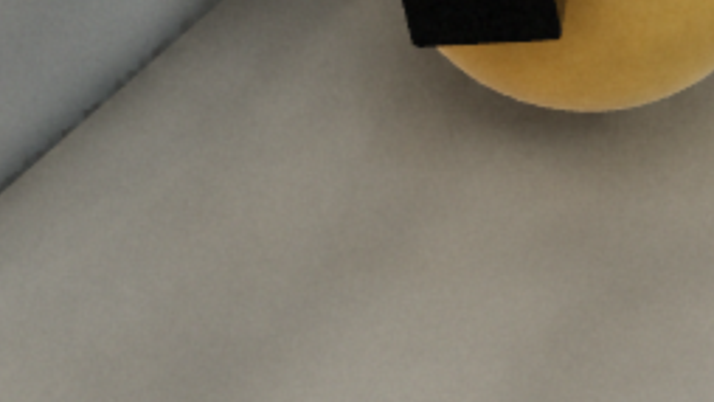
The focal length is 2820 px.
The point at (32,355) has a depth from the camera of 40.0 cm.
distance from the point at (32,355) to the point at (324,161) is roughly 5.8 cm
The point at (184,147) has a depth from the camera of 43.0 cm.
